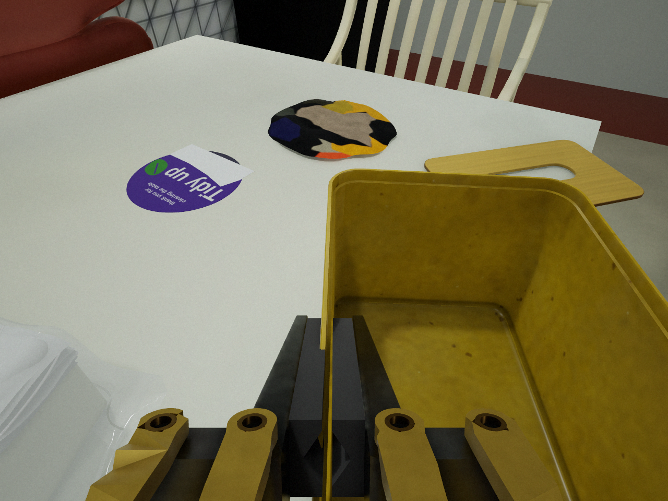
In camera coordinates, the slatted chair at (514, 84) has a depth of 94.2cm.
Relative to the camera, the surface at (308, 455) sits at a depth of 9.7cm.
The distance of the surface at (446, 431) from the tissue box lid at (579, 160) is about 49.4cm.
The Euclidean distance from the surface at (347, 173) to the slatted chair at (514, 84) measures 91.3cm.
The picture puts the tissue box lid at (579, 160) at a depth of 47.5cm.
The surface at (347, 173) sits 20.7cm from the camera.
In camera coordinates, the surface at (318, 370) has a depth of 11.4cm.
